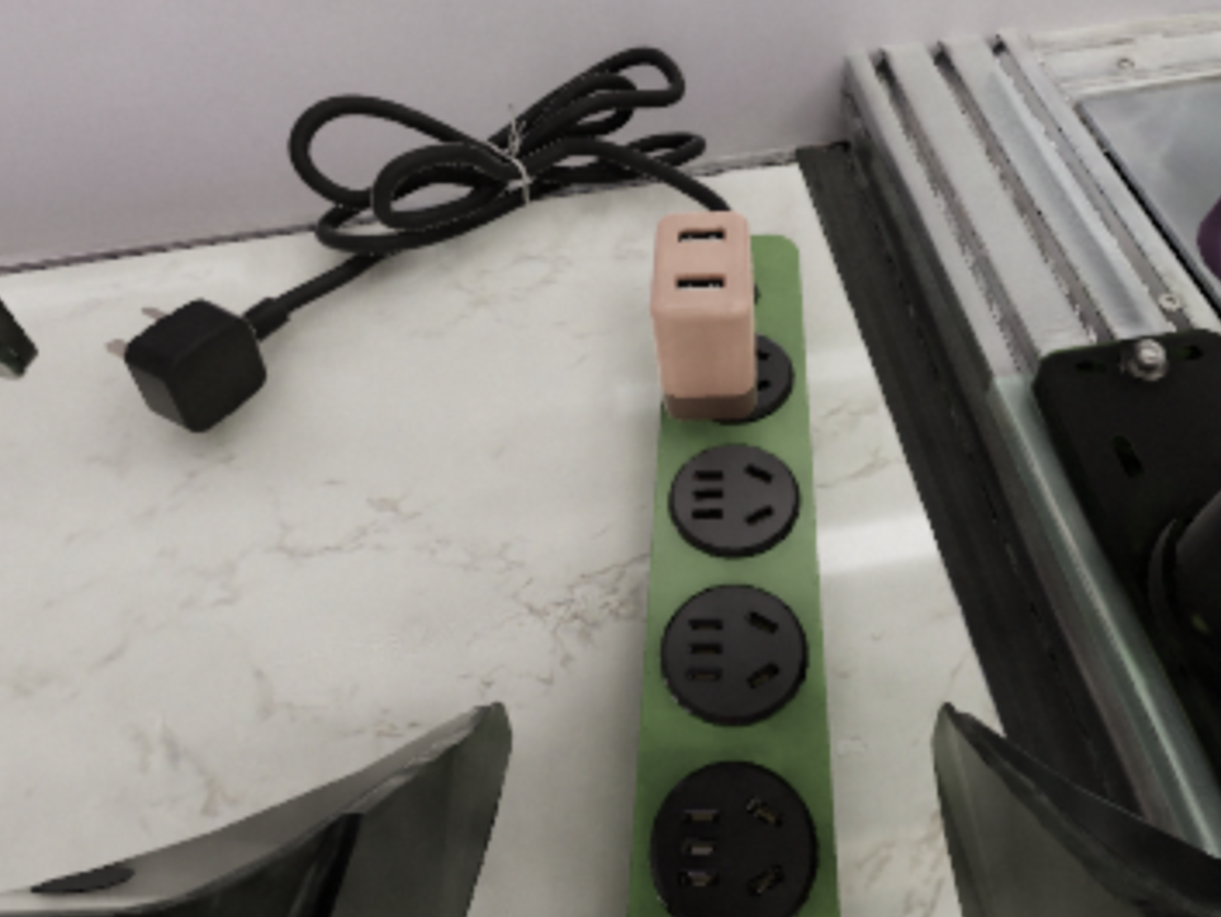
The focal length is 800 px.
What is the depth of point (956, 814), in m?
0.131
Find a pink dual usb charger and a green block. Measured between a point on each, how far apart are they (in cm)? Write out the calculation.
Pink dual usb charger: pixel (693, 337), depth ≈ 20.4 cm
Green block: pixel (755, 659), depth ≈ 19.6 cm
Difference in the image plane ≈ 8.2 cm
Depth difference = 20.4 - 19.6 = 0.8 cm
Total distance = √(difference in the image plane² + depth difference²) = √(8.2² + 0.8²) = 8.2 cm
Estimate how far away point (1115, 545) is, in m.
0.235
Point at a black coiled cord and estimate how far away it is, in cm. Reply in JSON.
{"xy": [205, 337], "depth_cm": 25.8}
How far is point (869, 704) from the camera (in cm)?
22.1
